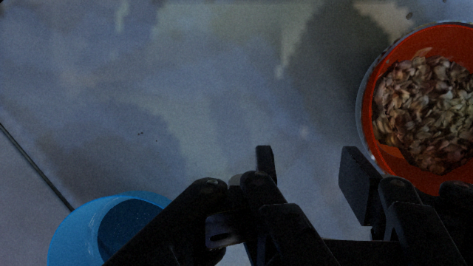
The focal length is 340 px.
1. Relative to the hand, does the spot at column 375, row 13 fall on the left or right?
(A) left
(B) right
B
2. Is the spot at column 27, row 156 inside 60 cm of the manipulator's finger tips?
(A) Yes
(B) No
A
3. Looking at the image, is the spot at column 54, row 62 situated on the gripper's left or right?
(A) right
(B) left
B
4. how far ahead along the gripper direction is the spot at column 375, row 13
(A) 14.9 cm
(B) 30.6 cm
A
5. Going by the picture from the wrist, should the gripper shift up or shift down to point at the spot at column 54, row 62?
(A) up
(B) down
A
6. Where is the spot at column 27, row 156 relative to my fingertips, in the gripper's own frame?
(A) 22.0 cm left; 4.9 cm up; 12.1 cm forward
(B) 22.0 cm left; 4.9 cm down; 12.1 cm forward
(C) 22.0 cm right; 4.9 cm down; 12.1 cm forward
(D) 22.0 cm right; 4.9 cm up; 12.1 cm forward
B
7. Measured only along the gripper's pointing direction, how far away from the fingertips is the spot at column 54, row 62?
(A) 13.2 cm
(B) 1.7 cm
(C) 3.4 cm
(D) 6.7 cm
A
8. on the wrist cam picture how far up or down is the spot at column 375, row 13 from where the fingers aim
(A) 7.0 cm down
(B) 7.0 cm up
B
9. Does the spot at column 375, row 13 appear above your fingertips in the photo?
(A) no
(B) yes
B
